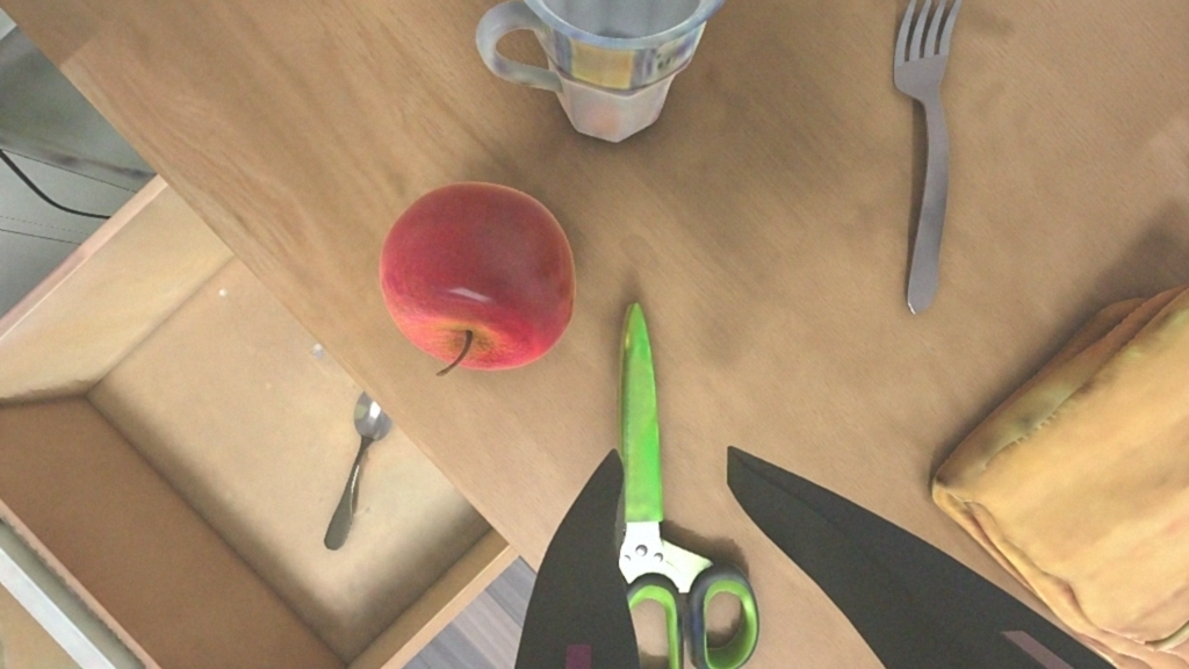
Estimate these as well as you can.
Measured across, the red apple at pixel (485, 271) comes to 6.9 centimeters.
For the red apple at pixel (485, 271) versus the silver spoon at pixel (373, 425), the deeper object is the silver spoon.
